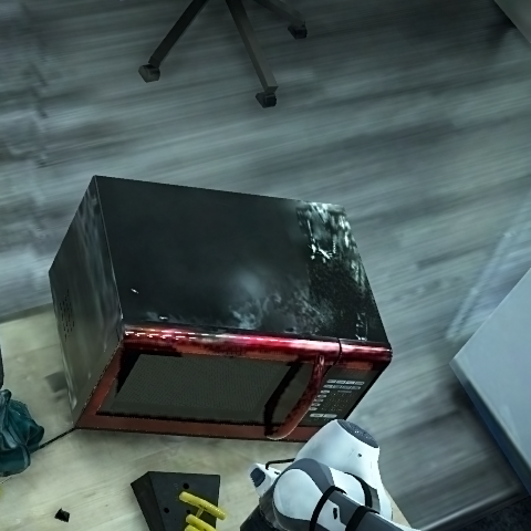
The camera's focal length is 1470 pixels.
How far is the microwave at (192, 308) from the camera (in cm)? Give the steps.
Real size ~ 56.2 cm
Opposite edges: (53, 299), (382, 322)
Apparent size = sqrt((382 - 53)**2 + (322 - 299)**2) = 330 px
Depth = focal length * real size / apparent size = 1470 * 56.2 / 330 = 250.3 cm
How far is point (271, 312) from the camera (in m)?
2.393
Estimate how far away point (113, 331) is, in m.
2.296
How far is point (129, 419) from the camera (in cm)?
243.0
